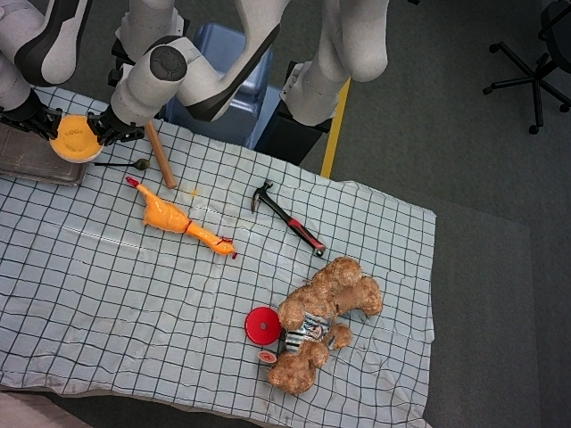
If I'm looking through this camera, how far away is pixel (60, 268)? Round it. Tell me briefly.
Depth: 1.1 meters.
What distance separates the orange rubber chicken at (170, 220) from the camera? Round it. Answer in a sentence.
The orange rubber chicken at (170, 220) sits about 1.2 meters away.
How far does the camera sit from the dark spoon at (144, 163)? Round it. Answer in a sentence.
It's about 1.3 meters away.
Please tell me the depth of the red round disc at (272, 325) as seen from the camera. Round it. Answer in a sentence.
The red round disc at (272, 325) sits about 1.2 meters away.
